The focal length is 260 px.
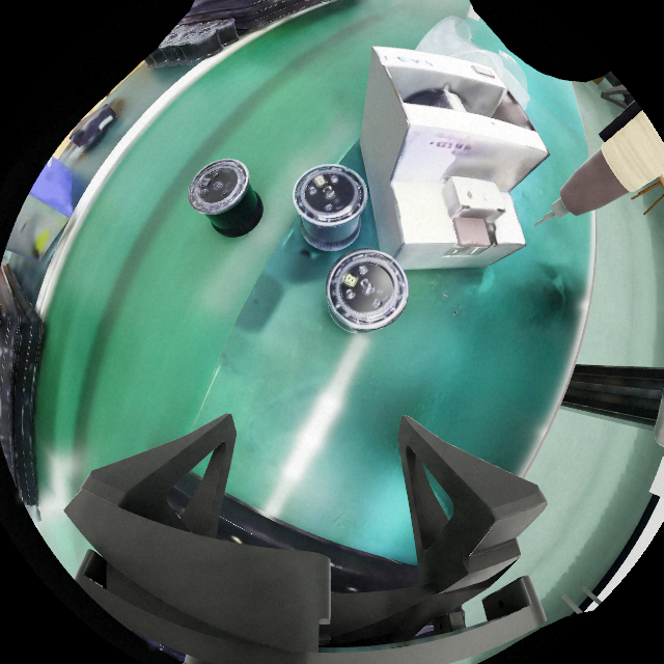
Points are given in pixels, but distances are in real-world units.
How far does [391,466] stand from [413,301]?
0.642ft

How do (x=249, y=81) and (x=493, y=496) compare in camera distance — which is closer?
(x=493, y=496)

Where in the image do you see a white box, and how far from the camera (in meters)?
(450, 199), 0.196 meters

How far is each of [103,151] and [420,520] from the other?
2.413ft

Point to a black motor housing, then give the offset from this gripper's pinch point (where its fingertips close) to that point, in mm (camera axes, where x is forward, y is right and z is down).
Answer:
(217,188), offset (111, -113, -197)

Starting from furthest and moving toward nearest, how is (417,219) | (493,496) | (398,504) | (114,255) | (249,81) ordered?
(249,81) > (114,255) > (398,504) > (417,219) > (493,496)

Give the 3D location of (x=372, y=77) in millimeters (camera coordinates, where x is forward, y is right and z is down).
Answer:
(172, 41, -253)

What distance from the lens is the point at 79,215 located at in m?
0.30

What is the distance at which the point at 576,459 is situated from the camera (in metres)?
0.99

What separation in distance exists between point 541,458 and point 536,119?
1504mm

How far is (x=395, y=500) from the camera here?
0.28 metres

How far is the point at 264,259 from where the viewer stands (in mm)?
298

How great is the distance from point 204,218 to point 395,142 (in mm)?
259

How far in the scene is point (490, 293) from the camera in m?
0.29

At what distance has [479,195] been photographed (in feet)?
0.60

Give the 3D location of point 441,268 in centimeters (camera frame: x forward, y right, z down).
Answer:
(28.7, 12.9, -7.5)

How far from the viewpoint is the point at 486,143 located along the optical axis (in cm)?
14.3

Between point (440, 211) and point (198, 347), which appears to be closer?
point (440, 211)

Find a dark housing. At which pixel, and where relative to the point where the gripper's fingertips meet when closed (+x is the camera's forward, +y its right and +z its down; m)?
[342, 189], offset (0.107, 0.018, -0.183)

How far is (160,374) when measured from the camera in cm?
29.0
